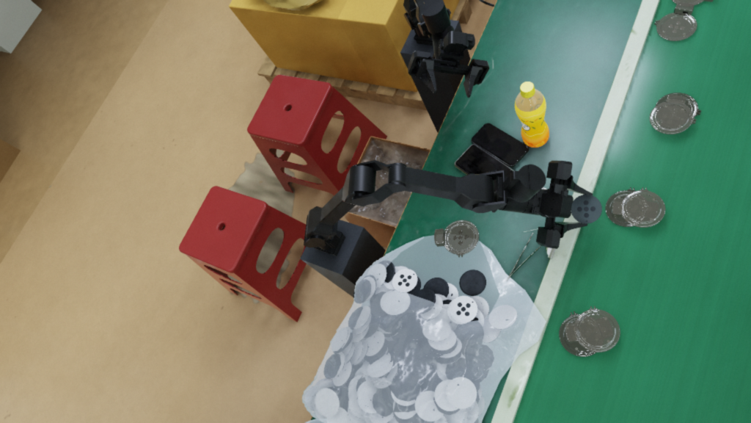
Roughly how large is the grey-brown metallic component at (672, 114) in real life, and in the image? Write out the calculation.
True size ≈ 9.1 cm
Edges: (651, 124), (688, 107)
Size in the image = sqrt((688 - 651)^2 + (124 - 107)^2) = 41 px
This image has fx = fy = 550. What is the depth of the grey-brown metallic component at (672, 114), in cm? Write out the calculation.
Distance from the camera = focal length * true size / size in the image = 550 * 9.1 / 41 = 122.1 cm
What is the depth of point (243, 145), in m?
2.78
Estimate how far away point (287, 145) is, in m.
2.11
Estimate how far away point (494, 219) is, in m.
1.36
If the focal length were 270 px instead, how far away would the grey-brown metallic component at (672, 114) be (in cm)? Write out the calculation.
Distance from the camera = focal length * true size / size in the image = 270 * 9.1 / 41 = 59.9 cm
